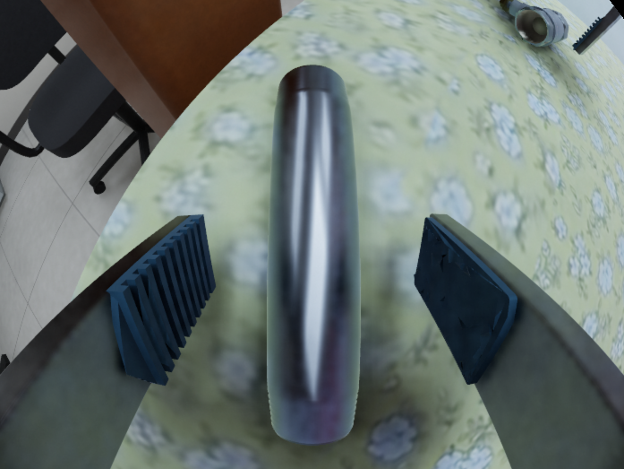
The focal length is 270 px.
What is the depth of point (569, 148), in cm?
11.7
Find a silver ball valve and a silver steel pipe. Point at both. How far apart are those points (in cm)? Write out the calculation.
Silver ball valve: at (525, 36), depth ≈ 13.1 cm
Silver steel pipe: at (298, 394), depth ≈ 7.4 cm
Offset in the image plane ≈ 31.2 cm
Depth offset = 13.1 − 7.4 = 5.7 cm
Total distance = √(offset in the image plane² + depth offset²) = √(31.2² + 5.7²) = 31.7 cm
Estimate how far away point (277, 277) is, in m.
0.08
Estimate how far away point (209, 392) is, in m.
0.10
